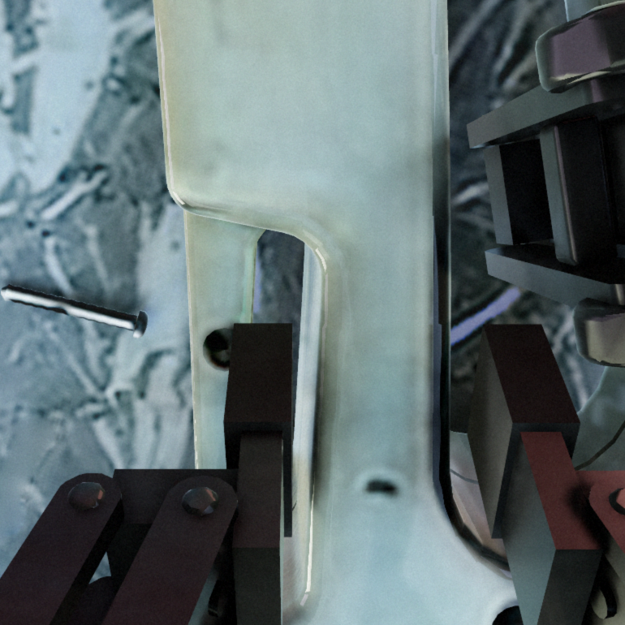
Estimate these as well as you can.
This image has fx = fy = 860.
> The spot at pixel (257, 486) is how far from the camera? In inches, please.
approx. 3.2 in
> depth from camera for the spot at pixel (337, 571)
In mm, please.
approx. 100 mm
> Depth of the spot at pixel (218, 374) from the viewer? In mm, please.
approx. 114 mm
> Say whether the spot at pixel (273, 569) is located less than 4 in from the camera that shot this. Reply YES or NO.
YES
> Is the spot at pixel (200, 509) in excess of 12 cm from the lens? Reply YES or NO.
NO
